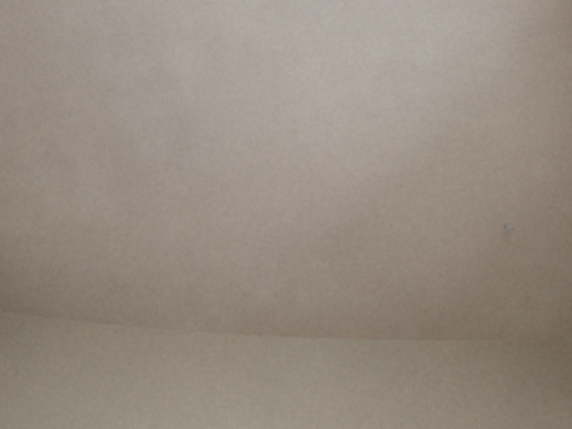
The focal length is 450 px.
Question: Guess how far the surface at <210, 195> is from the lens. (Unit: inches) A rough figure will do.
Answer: 69 inches.

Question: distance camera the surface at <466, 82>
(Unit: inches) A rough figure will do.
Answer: 57 inches.

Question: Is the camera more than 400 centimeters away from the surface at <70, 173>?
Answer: Nope.

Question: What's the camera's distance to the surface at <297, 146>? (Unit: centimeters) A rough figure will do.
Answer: 162 centimeters.

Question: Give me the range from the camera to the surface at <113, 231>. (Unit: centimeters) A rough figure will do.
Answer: 188 centimeters.

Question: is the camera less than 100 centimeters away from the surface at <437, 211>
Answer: Nope.

